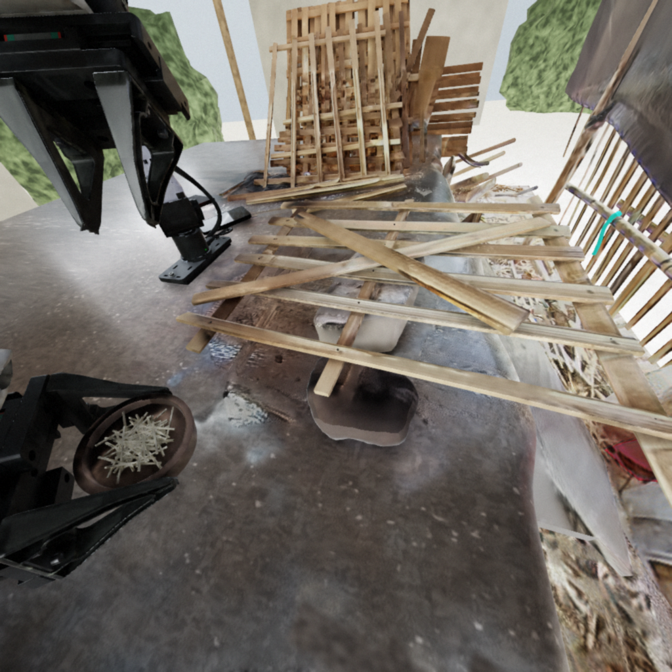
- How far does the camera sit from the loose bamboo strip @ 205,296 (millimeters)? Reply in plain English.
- 368 mm, roughly.
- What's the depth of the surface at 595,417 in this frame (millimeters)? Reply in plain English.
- Its depth is about 201 mm.
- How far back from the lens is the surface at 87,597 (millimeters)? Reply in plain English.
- The depth is 231 mm.
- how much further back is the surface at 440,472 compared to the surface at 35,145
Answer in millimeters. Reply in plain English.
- 123 mm.
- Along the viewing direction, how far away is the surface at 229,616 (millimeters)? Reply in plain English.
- 215 mm or so.
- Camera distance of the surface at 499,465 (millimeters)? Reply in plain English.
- I'd estimate 280 mm.
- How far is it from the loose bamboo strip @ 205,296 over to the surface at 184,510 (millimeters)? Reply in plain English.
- Best guess: 256 mm.
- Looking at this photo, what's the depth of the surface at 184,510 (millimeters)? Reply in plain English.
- Looks like 273 mm.
